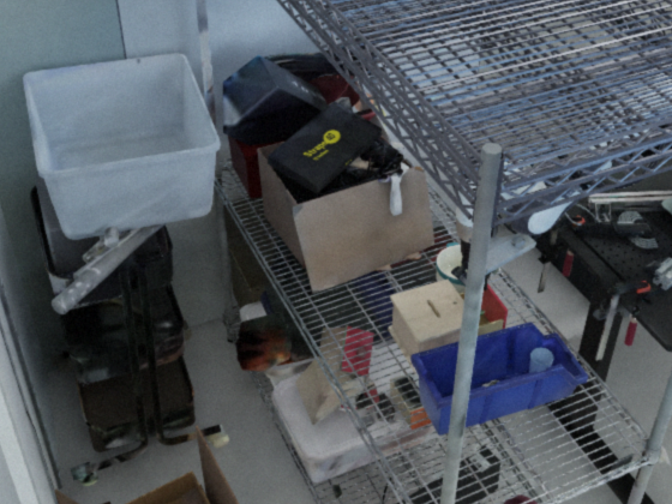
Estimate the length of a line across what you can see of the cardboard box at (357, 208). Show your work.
Actual span ≈ 42.3 cm
Edges: (268, 221), (429, 199)
Span in the image = √((429 - 268)² + (221 - 199)²) = 162 px
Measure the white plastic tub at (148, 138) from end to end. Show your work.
Actual span ≈ 42.0 cm
Edges: (36, 158), (214, 128)
Span in the image = √((214 - 36)² + (158 - 128)²) = 181 px
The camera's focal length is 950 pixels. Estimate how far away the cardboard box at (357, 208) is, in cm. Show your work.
Distance = focal length × actual span / span in the image = 950 × 42.3 / 162 = 248.1 cm
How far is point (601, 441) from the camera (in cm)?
275.2
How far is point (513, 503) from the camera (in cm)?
227.9
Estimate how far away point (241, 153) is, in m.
2.51
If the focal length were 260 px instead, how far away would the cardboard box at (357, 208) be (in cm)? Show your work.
Distance = focal length × actual span / span in the image = 260 × 42.3 / 162 = 67.9 cm
